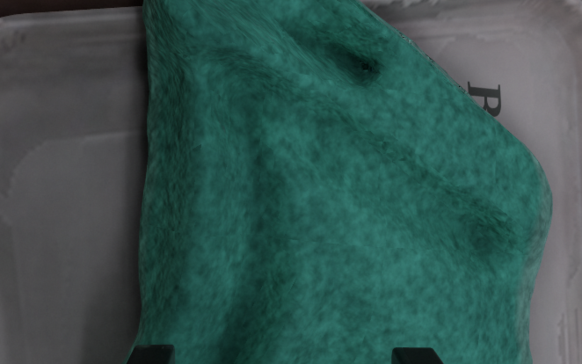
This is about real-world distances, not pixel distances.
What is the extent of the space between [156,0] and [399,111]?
7.9 centimetres

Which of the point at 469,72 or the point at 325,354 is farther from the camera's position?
the point at 469,72

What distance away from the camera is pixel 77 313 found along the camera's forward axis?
0.267 metres

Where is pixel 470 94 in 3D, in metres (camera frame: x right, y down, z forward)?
(0.055, -0.027, 0.317)

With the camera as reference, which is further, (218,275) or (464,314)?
(464,314)

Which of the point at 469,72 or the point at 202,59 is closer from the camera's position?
the point at 202,59

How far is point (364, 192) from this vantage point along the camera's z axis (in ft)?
0.914

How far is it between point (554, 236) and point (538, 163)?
0.113ft

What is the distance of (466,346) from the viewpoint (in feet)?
0.968

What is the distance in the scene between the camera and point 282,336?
0.878 ft

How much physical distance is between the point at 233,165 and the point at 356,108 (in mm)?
38

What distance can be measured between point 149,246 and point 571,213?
0.150 metres

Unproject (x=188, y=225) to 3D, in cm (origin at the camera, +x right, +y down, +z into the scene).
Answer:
(-2.4, 1.0, 24.5)

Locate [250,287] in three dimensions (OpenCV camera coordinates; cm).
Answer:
(-1.1, 2.8, 27.2)

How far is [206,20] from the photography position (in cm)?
23.1

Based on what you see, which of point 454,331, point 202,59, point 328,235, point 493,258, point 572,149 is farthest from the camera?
point 572,149

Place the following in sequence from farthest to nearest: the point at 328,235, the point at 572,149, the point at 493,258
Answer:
the point at 572,149 → the point at 493,258 → the point at 328,235

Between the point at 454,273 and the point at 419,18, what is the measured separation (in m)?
0.075

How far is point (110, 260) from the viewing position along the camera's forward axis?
26.9cm

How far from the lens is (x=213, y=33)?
23.1 centimetres

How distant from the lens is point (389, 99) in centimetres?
27.8

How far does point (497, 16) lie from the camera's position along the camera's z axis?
0.317 meters

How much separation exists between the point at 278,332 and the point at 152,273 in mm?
37
